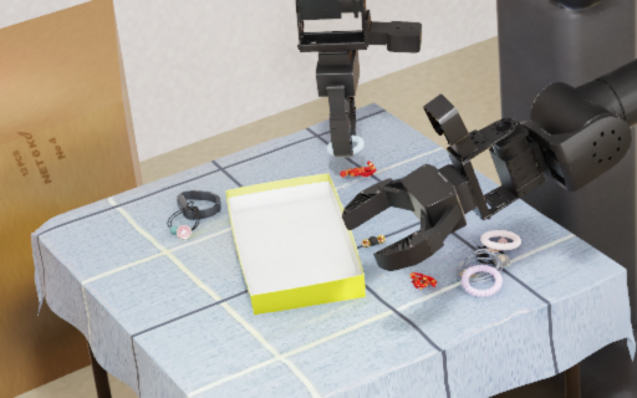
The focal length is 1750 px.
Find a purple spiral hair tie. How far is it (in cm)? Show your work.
Pixel: (487, 268)
Edges: (461, 281), (502, 281)
Size in the image = 502 - 461 = 41 px
Physical size ≈ 5.3 cm
Depth = focal length * physical size / size in the image = 1750 * 5.3 / 41 = 226.2 cm
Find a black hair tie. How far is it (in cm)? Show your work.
Pixel: (182, 231)
Edges: (171, 232), (200, 211)
Size in the image = sqrt((200 - 171)^2 + (232 - 211)^2) = 36 px
Physical size ≈ 5.3 cm
Depth = focal length * physical size / size in the image = 1750 * 5.3 / 36 = 257.6 cm
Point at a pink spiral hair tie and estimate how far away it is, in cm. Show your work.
Pixel: (500, 246)
Edges: (480, 240), (521, 240)
Size in the image = 521 - 480 = 41 px
Physical size ≈ 5.6 cm
Depth = focal length * physical size / size in the image = 1750 * 5.6 / 41 = 239.0 cm
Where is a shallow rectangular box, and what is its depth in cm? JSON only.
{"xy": [289, 229], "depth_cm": 250.2}
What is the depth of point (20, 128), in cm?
293.0
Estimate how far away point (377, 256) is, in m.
2.091
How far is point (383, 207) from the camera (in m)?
2.191
